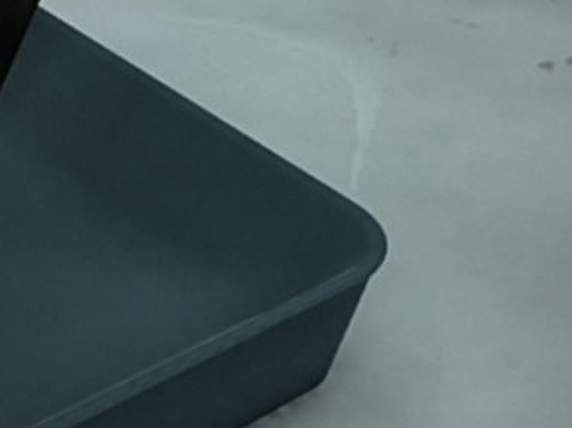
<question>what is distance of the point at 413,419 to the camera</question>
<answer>243 mm</answer>
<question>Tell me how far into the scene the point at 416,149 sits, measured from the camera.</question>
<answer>337 mm</answer>
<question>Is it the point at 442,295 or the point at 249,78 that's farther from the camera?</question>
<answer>The point at 249,78</answer>
